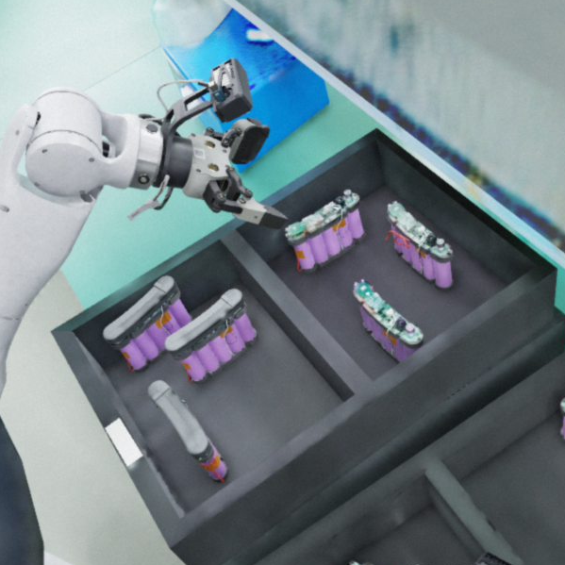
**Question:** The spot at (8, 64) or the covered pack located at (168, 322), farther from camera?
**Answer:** The spot at (8, 64).

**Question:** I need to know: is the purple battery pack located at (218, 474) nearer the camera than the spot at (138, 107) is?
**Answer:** Yes.

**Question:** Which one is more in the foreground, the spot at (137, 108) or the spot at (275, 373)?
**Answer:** The spot at (275, 373).

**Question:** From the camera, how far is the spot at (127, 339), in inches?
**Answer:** 41.0 inches.

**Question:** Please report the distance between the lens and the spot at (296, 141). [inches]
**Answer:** 59.5 inches.

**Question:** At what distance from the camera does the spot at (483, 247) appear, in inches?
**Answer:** 40.7 inches.

